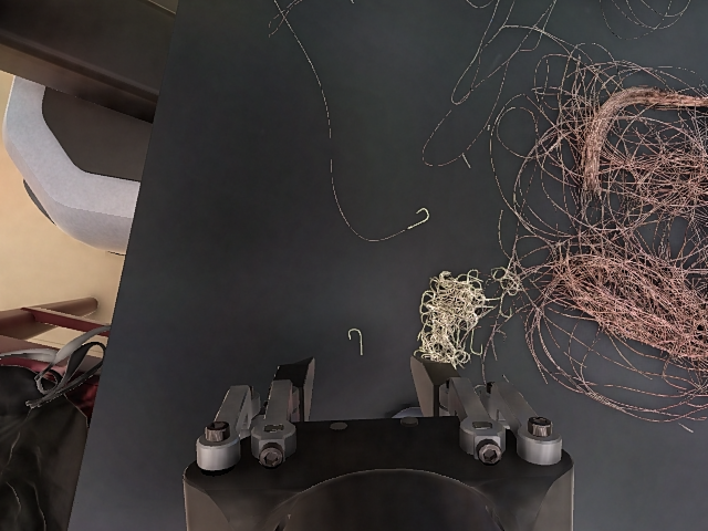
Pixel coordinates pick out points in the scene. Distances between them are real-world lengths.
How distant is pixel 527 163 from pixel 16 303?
110.2cm

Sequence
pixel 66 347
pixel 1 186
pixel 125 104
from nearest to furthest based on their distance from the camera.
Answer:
pixel 66 347 < pixel 125 104 < pixel 1 186

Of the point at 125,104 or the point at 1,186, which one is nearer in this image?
the point at 125,104

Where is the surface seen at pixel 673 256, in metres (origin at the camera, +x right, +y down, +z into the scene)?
(0.190, -0.006, 0.288)

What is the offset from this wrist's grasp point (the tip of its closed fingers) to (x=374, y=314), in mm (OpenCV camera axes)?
(8, -18, 49)

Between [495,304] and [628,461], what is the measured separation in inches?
4.62

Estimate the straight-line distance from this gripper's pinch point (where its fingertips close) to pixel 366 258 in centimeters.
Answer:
7.2

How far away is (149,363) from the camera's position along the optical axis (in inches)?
10.84

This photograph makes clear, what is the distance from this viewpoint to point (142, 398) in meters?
0.274

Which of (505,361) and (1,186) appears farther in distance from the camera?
(1,186)

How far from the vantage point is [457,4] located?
296mm

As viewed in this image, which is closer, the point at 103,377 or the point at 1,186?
the point at 103,377

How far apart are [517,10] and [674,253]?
6.89 inches

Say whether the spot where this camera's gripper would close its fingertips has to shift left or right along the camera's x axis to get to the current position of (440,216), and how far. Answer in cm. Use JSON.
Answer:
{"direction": "right", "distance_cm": 4.7}

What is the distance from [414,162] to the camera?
0.288m

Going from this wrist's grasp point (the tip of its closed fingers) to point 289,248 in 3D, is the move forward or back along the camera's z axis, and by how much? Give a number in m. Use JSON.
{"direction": "forward", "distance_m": 0.050}

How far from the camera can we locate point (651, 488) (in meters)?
0.277

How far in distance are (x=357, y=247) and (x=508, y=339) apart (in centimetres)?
10.3

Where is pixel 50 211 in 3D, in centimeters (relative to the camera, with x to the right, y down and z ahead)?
(-49.4, -8.7, 78.8)

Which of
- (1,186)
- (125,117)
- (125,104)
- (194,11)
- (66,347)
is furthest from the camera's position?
(1,186)

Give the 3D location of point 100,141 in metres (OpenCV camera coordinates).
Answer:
(-0.399, -0.195, 0.760)

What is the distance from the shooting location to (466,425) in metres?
0.121

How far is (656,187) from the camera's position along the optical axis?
286mm

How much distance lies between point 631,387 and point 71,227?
824 millimetres

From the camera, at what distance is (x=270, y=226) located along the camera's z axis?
0.283 meters

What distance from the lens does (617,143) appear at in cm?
28.0

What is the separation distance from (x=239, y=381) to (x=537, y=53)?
0.867 ft
